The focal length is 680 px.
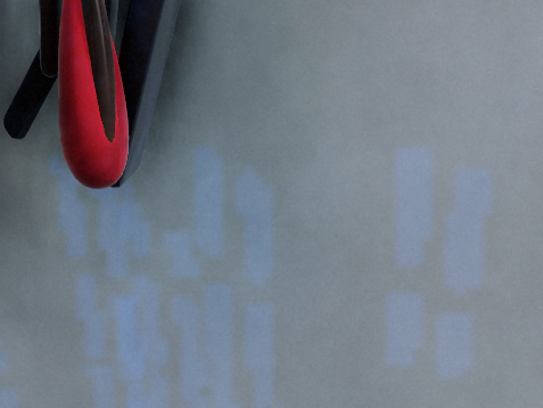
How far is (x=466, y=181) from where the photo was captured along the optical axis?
0.180 m

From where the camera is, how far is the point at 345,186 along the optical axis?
0.625ft

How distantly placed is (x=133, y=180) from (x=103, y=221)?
2.1 centimetres

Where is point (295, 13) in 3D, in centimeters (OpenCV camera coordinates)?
(0.6, -4.8, 17.6)

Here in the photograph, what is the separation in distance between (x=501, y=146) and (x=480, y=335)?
0.057 metres

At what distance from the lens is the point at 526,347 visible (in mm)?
194

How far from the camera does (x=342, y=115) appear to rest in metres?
0.183

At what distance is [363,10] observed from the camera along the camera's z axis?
171mm

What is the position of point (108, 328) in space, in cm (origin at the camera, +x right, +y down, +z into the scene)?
(-5.9, 4.5, 23.8)

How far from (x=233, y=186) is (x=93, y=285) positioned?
69mm

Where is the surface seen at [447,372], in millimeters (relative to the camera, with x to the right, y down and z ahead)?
(53, 51, 204)

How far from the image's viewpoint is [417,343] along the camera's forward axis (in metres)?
0.204

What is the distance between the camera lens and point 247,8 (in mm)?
179

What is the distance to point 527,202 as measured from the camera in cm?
17.8

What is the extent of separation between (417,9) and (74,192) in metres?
0.119

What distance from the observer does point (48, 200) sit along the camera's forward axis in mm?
223

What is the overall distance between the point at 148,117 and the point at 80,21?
36mm
